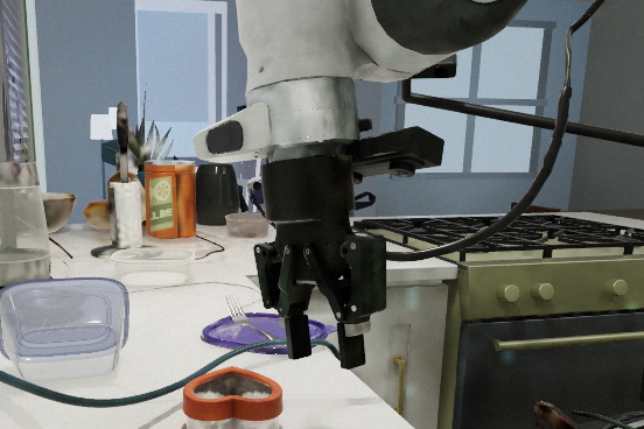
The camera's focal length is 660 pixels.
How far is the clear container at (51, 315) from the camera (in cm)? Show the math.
Physical size ≈ 14.8 cm
Edge pixels: (0, 330), (126, 330)
Size in the image = 126 - 0 = 126 px
Distance = focal length * physical size / size in the image = 660 * 14.8 / 126 = 77.5 cm
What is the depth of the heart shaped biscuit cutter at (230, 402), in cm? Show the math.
Physical size ≈ 9.8 cm
Edge pixels: (182, 402), (283, 402)
Size in the image = 283 - 182 = 101 px
Distance = focal length * physical size / size in the image = 660 * 9.8 / 101 = 64.0 cm
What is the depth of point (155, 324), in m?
1.029
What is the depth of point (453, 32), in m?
0.436
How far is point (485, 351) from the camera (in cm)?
153.9
